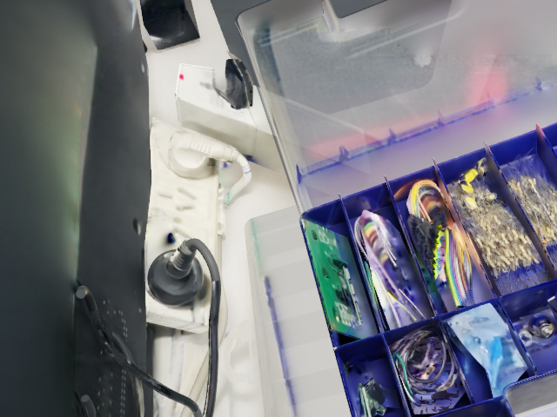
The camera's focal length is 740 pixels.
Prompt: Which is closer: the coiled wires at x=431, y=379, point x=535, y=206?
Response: the coiled wires at x=431, y=379

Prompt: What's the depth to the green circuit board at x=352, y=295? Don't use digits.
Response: four hundred twenty-three millimetres

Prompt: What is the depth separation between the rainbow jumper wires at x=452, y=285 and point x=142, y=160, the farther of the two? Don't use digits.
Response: two hundred ten millimetres

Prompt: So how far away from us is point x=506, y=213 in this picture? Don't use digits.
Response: four hundred thirty-six millimetres

